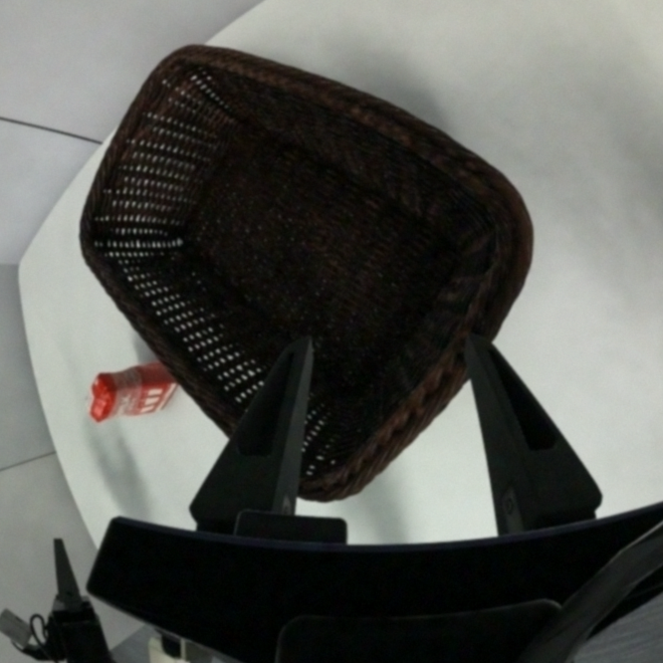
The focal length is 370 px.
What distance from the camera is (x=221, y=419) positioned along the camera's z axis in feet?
0.650

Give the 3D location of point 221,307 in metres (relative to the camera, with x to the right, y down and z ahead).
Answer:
(-0.085, -0.019, 0.277)

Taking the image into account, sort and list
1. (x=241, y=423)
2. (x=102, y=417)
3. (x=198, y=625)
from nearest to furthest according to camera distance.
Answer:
(x=198, y=625) → (x=241, y=423) → (x=102, y=417)

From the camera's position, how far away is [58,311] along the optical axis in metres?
0.466

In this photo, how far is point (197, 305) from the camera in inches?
10.27

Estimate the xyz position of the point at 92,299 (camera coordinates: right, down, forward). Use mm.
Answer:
(-317, -45, 416)

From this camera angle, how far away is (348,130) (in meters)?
0.183

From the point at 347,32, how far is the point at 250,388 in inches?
12.18

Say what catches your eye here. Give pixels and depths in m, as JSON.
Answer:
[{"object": "dark brown woven basket", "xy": [364, 153], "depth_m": 0.191}]

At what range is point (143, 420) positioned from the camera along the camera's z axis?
386mm

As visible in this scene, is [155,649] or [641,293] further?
[155,649]

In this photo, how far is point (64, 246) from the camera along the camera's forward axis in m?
0.449

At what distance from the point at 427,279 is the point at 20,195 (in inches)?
23.59

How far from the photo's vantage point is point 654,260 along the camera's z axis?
17.9 cm

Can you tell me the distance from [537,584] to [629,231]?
24.9 cm

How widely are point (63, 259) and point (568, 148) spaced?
62.5 cm

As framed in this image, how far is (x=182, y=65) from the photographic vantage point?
210 millimetres

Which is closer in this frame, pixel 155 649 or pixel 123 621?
pixel 155 649
